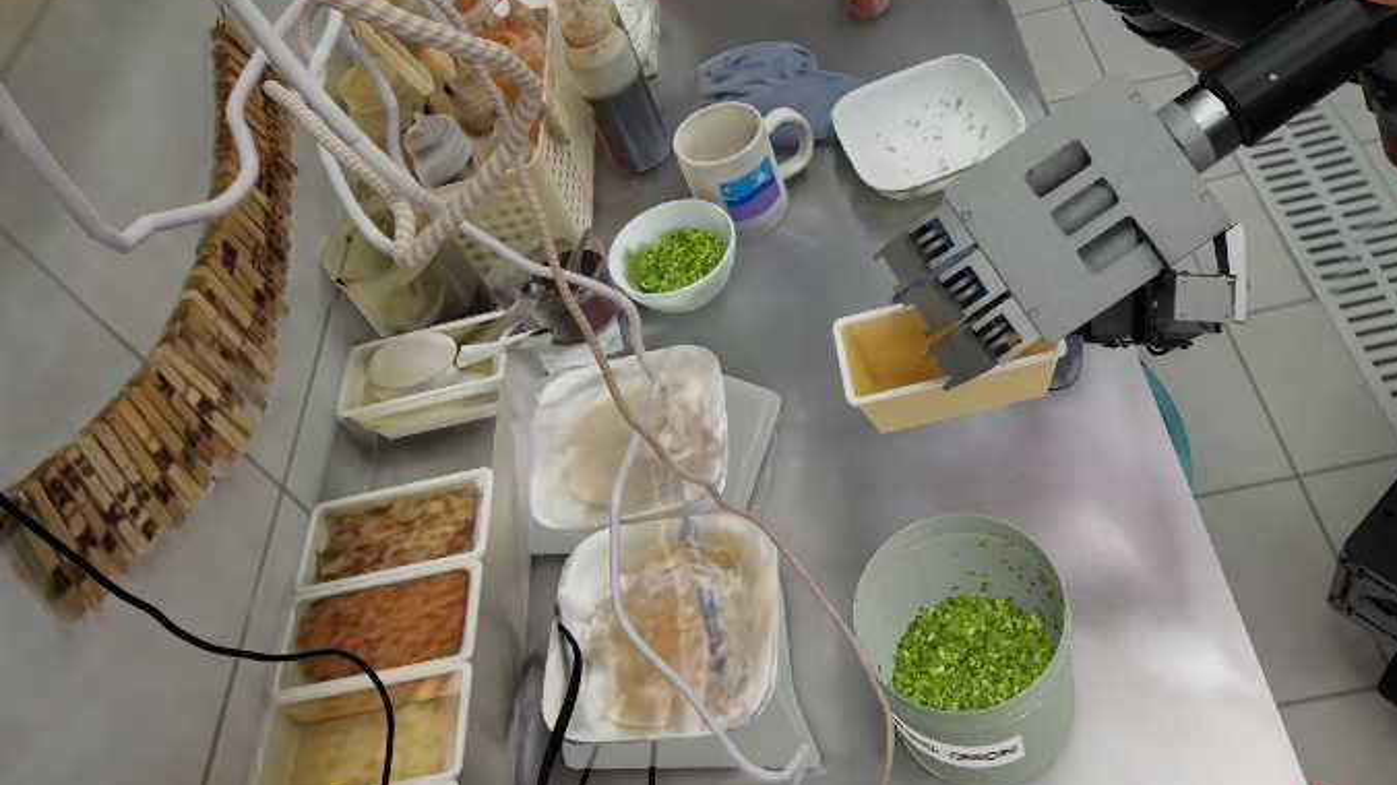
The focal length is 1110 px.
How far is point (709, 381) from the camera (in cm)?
83.1
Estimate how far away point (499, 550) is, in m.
0.767
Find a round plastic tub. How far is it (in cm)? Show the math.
Pixel: (966, 703)
Edge pixels: (918, 520), (1035, 773)
Span in the image = sqrt((1035 - 918)^2 + (773 - 520)^2) = 279 px
Physical span: about 15.7 cm
Distance = focal length * physical span / span in the image = 1110 * 15.7 / 279 = 62.5 cm
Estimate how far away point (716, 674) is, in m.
0.675
